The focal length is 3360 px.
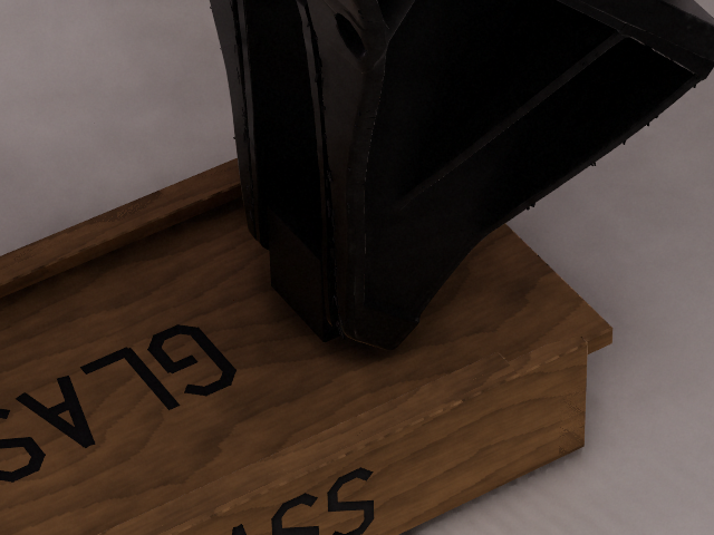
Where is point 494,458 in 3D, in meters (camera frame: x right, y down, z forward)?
(0.024, 0.033, 0.578)

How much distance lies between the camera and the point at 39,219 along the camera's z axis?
2.105ft

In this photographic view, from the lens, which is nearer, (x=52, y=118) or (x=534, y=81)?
(x=534, y=81)

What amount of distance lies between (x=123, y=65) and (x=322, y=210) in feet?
0.43

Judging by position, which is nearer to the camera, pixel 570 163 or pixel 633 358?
pixel 570 163

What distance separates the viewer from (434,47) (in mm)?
538

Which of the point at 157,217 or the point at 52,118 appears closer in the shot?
the point at 157,217

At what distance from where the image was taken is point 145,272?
596mm

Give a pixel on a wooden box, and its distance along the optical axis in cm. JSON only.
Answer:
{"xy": [415, 470], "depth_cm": 56.8}

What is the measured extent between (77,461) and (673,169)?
0.15 m

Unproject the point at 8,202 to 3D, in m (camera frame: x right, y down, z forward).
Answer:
(-0.067, -0.013, 0.645)

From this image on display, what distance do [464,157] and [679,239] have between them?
0.10 metres

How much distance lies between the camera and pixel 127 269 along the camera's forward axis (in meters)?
0.60

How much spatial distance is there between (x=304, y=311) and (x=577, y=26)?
3.14 inches

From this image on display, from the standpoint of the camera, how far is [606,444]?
1.942 feet

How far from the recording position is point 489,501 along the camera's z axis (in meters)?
0.58

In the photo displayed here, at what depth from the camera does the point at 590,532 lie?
576 millimetres

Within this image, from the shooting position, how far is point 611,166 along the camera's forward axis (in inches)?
25.47
